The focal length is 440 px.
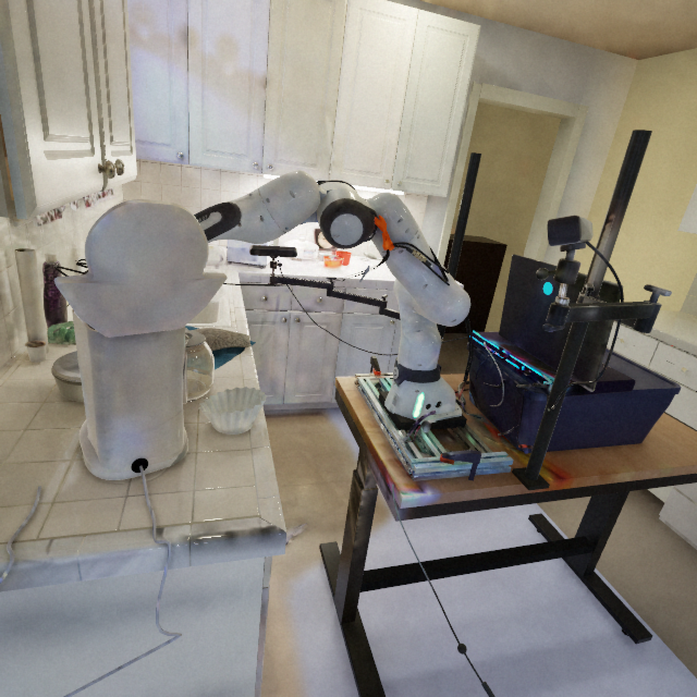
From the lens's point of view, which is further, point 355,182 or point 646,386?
point 355,182

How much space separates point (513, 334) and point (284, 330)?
148.1cm

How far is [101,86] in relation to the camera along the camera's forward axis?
78.2cm

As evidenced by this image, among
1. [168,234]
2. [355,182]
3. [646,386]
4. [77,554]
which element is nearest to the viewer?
[168,234]

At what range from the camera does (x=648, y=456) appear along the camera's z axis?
1277 millimetres

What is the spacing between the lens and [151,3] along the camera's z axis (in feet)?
6.600

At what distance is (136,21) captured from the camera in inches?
79.59

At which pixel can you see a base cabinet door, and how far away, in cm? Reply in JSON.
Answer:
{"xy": [309, 340], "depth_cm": 258.6}

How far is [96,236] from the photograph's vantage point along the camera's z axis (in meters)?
0.531

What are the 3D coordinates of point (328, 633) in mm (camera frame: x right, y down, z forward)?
(-70, 989, 1519)

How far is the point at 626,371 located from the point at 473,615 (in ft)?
3.470

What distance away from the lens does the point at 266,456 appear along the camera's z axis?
0.912 m

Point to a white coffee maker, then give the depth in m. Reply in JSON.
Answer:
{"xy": [142, 260], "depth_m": 0.579}

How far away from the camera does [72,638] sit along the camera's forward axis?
789 millimetres

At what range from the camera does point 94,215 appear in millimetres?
1936

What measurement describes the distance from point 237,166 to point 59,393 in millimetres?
1739

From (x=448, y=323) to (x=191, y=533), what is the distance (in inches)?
27.71

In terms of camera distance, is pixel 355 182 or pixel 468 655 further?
pixel 355 182

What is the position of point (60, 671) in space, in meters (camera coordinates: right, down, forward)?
(-0.535, 0.600, 0.812)
